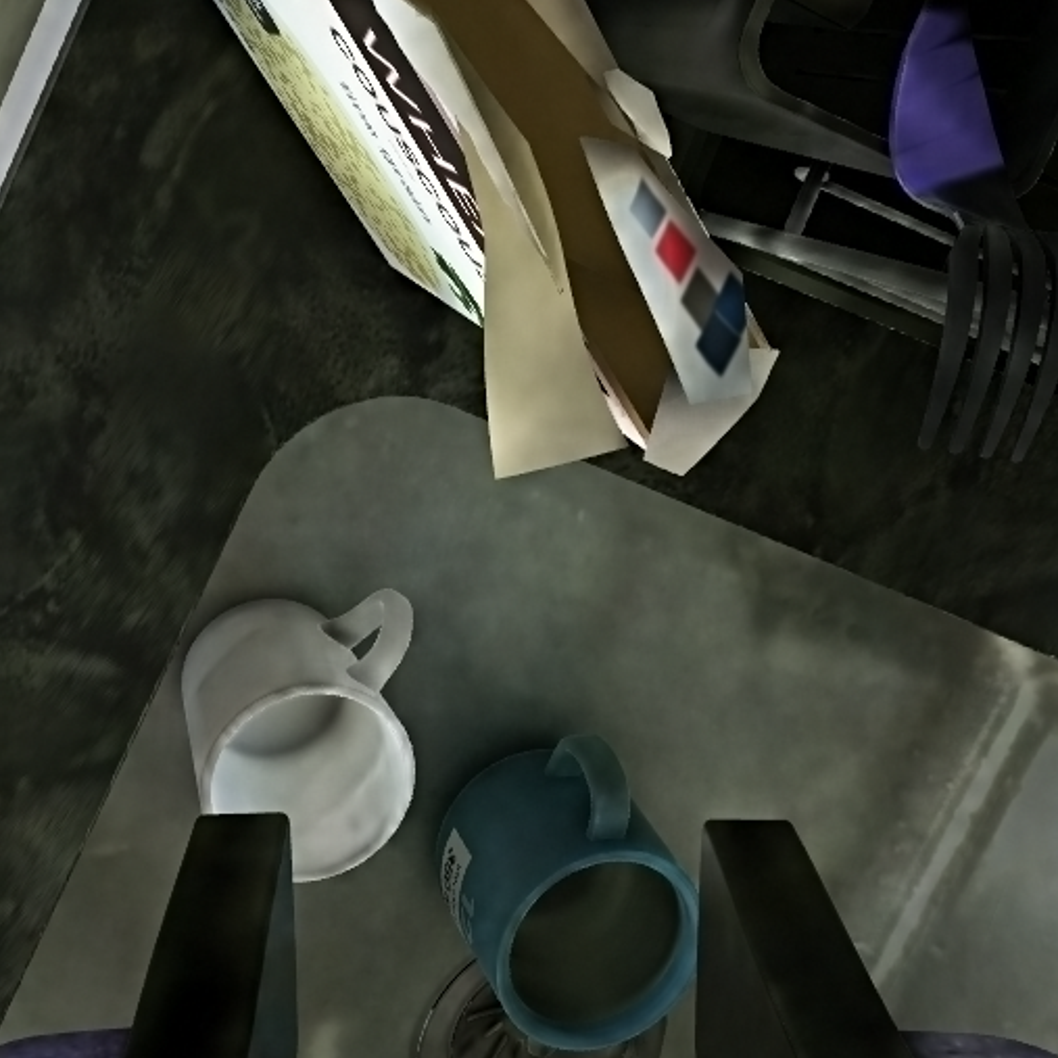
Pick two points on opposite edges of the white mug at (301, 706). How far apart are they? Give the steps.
Real span ~ 10.2 cm
Edges: (292, 601), (316, 880)
Span in pixels = sqrt((316 - 292)**2 + (880 - 601)**2) = 280 px
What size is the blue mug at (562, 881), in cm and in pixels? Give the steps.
Real span ~ 11.0 cm
Edges: (496, 764), (645, 1028)
Span in pixels = sqrt((645 - 496)**2 + (1028 - 764)**2) = 303 px
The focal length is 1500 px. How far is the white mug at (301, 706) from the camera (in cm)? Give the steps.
Depth = focal length * real span / span in pixels = 1500 * 10.2 / 280 = 54.6 cm
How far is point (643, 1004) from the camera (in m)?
0.56
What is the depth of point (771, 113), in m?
0.26
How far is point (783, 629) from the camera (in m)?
0.63
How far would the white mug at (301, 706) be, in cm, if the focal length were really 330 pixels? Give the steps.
Depth = focal length * real span / span in pixels = 330 * 10.2 / 280 = 12.0 cm
